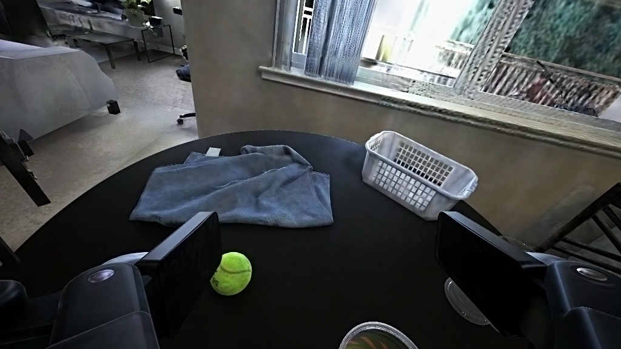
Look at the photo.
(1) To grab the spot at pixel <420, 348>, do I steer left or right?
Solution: right
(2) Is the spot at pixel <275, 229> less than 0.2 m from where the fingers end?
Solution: no
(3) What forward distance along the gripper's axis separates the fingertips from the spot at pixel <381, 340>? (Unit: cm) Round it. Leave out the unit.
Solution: 8
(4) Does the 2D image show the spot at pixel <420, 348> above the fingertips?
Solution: no
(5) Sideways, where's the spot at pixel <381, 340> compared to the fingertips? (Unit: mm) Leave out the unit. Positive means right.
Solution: 56
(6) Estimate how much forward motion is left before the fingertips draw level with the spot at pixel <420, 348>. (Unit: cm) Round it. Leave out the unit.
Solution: 21
